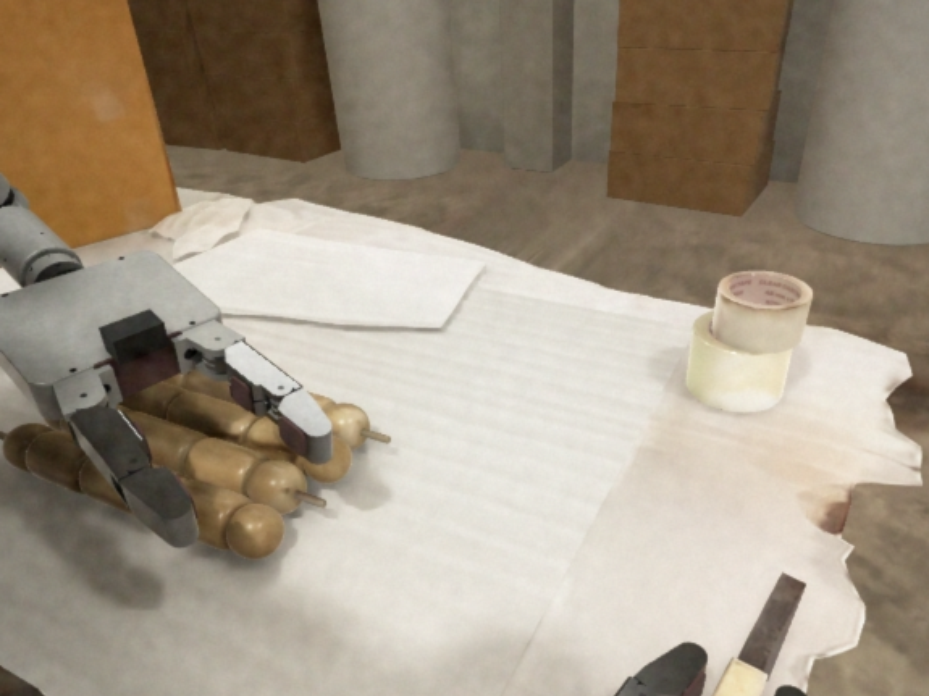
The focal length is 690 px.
Operator: need width of the clear tape roll at pixel (x=756, y=306)
Robot: 88 mm
Operator: how far away is the white foam sheet at pixel (x=320, y=273) from the clear tape roll at pixel (x=756, y=306)
Robot: 653 mm
Operator: How far is the white foam sheet at pixel (x=320, y=273) from where the picture was taken?
Robot: 1048 mm
